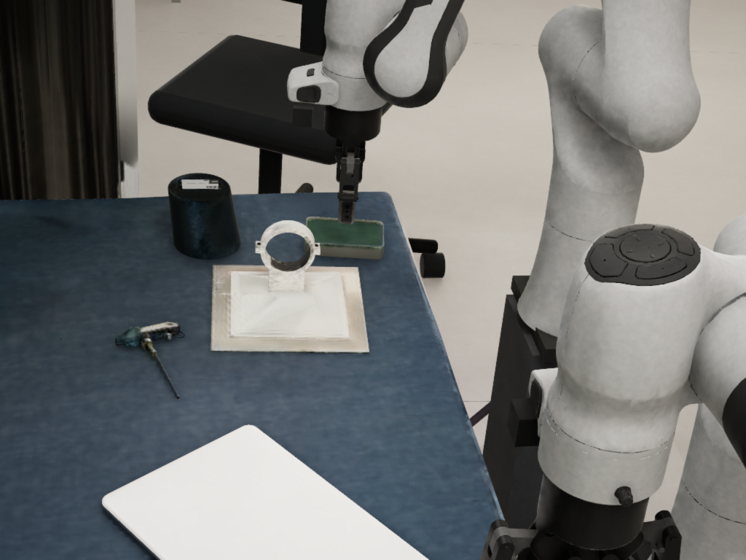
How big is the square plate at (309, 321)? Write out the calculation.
Real size ≈ 19.4 cm
Edge pixels: (212, 285), (360, 287)
Apparent size = sqrt((360 - 212)^2 + (287 - 285)^2) = 148 px
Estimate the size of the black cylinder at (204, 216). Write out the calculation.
Real size ≈ 12.2 cm
Edge pixels: (199, 172), (209, 259)
Apparent size = sqrt((209 - 199)^2 + (259 - 172)^2) = 88 px
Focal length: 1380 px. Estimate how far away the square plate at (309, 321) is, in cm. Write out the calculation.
Depth = focal length * real size / apparent size = 1380 * 19.4 / 148 = 180.9 cm
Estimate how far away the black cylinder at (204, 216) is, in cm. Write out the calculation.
Depth = focal length * real size / apparent size = 1380 * 12.2 / 88 = 191.3 cm
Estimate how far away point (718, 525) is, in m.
1.27
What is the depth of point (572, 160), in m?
1.64
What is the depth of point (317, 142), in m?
2.75
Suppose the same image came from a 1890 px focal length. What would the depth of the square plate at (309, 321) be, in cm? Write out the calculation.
Depth = focal length * real size / apparent size = 1890 * 19.4 / 148 = 247.7 cm
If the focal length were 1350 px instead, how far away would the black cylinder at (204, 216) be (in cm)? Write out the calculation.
Depth = focal length * real size / apparent size = 1350 * 12.2 / 88 = 187.2 cm
